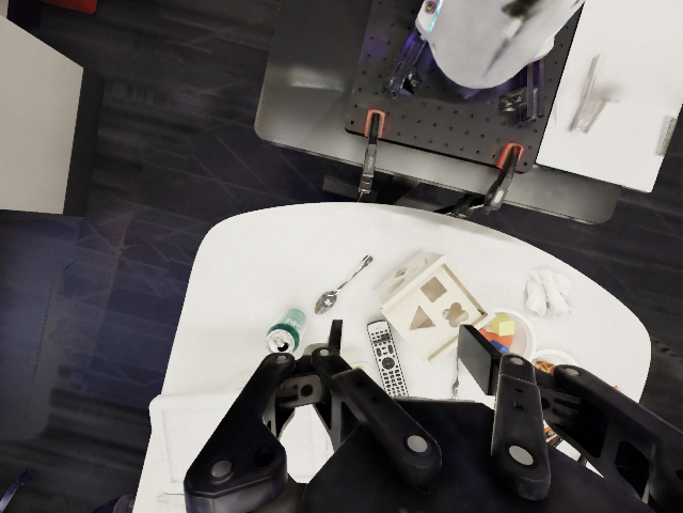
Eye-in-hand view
From where the picture was taken, the remote control at pixel [391, 388] is about 22.3 in away.
Looking through the camera, the spoon at pixel [319, 308] is about 22.2 in away.
Comparing how far the crumpled paper napkin at pixel [555, 294] and the spot at pixel [571, 186] are from the camera, the nearer is the spot at pixel [571, 186].
Measured from the camera, the farther of the green soda can at pixel [294, 321] and the spot at pixel [410, 195] is the spot at pixel [410, 195].
